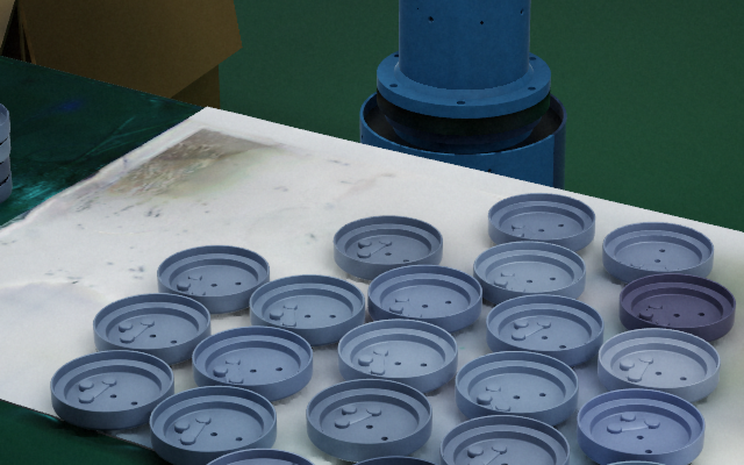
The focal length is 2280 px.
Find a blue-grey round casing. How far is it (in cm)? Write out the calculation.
Pixel: (479, 394)
Endpoints: (454, 381), (578, 392)
Apparent size = √((578 - 454)² + (392 - 381)²) = 124 px
Actual size ≈ 6.6 cm
Depth = focal length × actual size / apparent size = 2280 × 6.6 / 124 = 121.4 cm
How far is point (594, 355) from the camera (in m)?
1.221
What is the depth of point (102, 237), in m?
1.362
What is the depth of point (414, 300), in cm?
127.8
